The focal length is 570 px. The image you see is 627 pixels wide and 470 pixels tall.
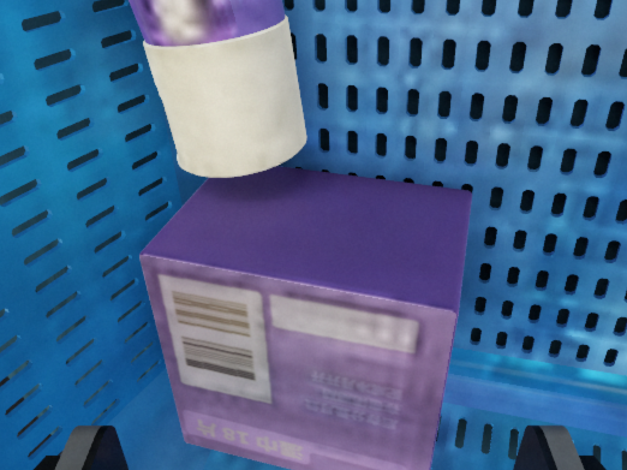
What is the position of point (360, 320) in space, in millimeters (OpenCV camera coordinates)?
(10, 17, 114)

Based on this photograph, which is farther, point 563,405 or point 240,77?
point 563,405

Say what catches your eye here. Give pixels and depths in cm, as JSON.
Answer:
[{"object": "purple small box", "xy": [306, 374], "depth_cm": 12.7}]

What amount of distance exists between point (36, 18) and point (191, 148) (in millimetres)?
72

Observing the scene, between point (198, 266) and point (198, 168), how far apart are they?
2.2 centimetres

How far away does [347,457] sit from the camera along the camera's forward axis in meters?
0.14

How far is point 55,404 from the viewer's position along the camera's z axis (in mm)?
140

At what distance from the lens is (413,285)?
0.11 metres

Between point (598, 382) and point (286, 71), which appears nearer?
point (286, 71)

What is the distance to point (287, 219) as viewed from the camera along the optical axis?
5.21 inches

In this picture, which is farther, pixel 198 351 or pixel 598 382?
pixel 598 382

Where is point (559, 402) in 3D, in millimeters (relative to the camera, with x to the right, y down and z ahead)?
(74, 50, 169)

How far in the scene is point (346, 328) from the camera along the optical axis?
0.381 feet

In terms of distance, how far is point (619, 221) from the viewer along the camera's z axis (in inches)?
5.42

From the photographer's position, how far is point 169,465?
16.9 cm

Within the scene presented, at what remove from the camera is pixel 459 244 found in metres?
0.12

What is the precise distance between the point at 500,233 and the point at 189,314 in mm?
82

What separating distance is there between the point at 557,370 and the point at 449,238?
0.237 feet
